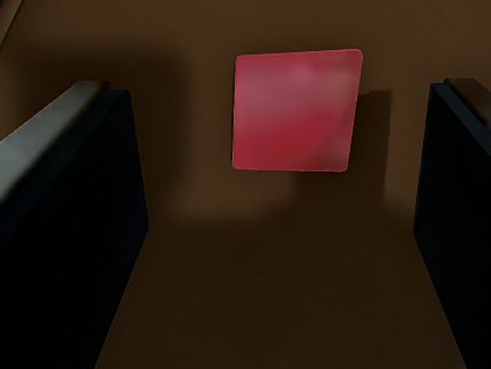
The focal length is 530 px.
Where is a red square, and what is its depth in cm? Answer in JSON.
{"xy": [318, 97], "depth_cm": 9.5}
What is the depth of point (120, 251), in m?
0.066
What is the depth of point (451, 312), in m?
0.063
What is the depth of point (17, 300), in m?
0.040
